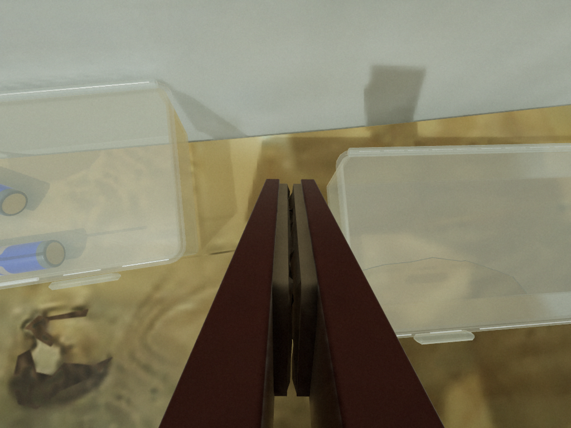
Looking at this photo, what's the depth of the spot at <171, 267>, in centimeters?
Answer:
About 14 cm from the camera.
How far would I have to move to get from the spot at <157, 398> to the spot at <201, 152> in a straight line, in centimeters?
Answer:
I'd say 13 cm.
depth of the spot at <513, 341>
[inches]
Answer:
It's 6 in away.
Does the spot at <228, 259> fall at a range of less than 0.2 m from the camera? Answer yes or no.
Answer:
Yes
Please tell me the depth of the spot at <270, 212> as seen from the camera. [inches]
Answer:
Its depth is about 2 in.
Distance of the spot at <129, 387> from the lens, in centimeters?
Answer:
That's 13 cm.
